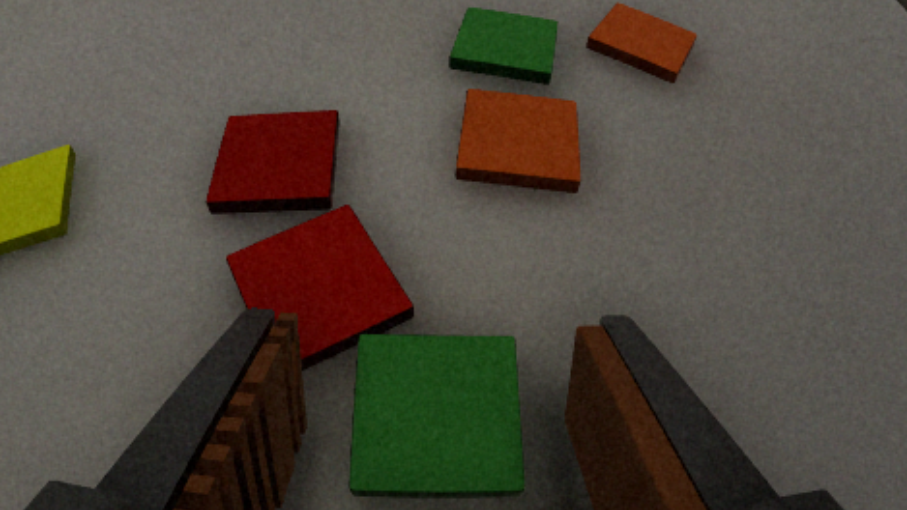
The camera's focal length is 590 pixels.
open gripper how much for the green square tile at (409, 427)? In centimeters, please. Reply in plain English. The real width of the green square tile at (409, 427) is roughly 2.5 centimeters.
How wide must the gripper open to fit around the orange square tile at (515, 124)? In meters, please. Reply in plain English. The orange square tile at (515, 124) measures 0.025 meters across.
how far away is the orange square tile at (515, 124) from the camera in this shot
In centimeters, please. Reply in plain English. From the lens, the orange square tile at (515, 124) is about 12.3 centimeters away.
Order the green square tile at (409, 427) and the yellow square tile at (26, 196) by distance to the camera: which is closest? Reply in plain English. Measured from the camera, the closer of the green square tile at (409, 427) and the yellow square tile at (26, 196) is the green square tile.
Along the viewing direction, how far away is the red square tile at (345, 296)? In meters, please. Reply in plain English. The red square tile at (345, 296) has a depth from the camera of 0.096 meters.
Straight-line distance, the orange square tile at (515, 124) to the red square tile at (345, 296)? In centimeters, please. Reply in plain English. The direct distance between the orange square tile at (515, 124) and the red square tile at (345, 296) works out to 5.3 centimeters.
